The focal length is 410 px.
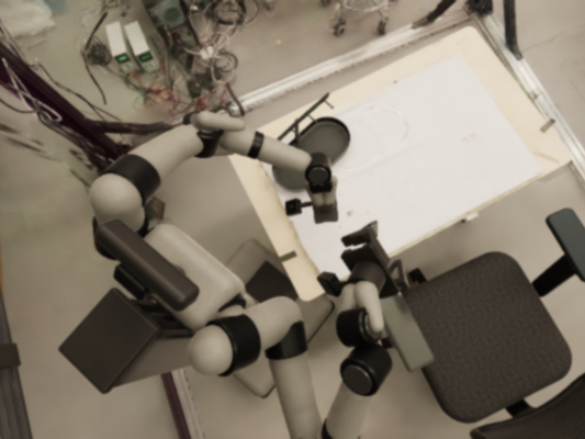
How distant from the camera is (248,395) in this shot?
1.784m

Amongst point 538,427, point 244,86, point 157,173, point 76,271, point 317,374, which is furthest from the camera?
point 244,86

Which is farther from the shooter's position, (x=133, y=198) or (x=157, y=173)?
(x=157, y=173)

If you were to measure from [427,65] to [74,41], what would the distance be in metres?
1.969

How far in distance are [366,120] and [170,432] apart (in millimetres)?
1515

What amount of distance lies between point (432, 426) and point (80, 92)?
2377 millimetres

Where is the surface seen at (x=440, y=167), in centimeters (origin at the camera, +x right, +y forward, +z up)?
(48.2, 132.2, 16.9)

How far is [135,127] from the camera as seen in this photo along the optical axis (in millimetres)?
2025

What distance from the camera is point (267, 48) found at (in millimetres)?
2229

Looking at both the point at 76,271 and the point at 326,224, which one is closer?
the point at 326,224

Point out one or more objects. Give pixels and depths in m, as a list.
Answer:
- office chair (487,318): 1.375 m
- black peg stand (332,138): 1.371 m

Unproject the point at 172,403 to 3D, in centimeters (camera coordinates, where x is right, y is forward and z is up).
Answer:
(-50.5, 175.5, -77.8)

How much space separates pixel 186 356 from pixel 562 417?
1.032 meters

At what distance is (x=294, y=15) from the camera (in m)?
2.271

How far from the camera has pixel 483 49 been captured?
1.442 meters

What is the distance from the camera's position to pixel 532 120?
136.1 centimetres

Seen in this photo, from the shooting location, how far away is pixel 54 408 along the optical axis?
72.15 inches

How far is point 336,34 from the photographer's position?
2.221 m
